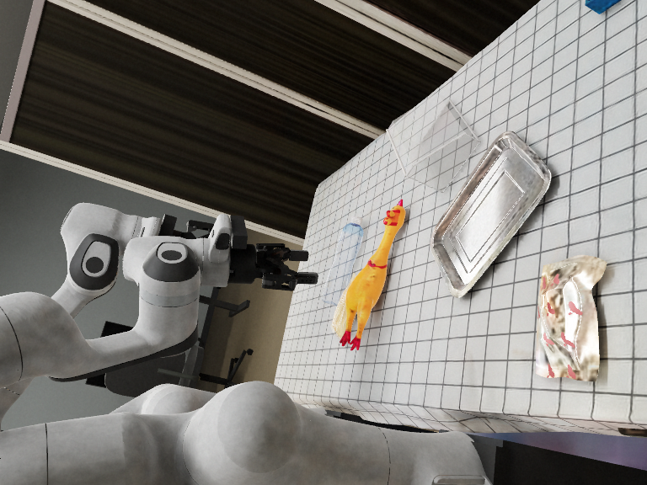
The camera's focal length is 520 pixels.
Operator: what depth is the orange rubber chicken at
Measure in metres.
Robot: 1.102 m.
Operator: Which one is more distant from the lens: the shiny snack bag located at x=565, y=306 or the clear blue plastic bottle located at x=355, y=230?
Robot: The clear blue plastic bottle.
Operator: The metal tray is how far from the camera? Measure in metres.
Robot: 0.833 m.
